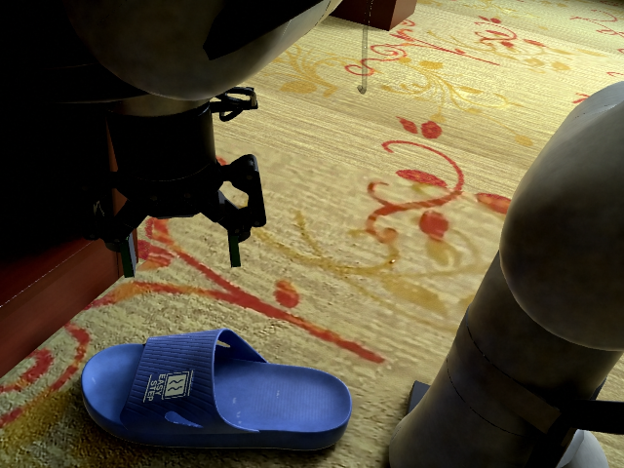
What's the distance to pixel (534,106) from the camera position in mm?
around 1521 mm
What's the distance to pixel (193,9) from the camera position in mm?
around 186 mm
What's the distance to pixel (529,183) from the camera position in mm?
around 267 mm
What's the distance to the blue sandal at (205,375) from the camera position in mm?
around 489 mm
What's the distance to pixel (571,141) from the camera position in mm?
around 270 mm
